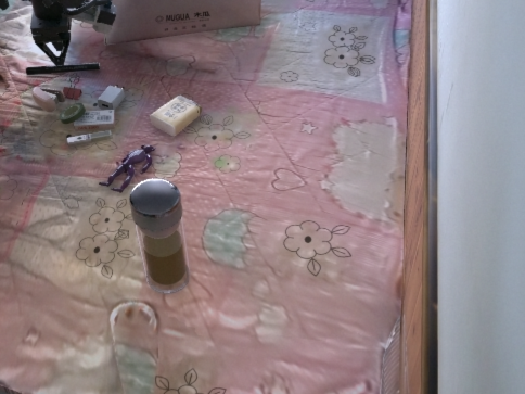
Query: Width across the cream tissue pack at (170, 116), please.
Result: 78 mm
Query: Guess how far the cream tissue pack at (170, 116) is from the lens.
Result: 1400 mm
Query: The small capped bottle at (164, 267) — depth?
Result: 1121 mm
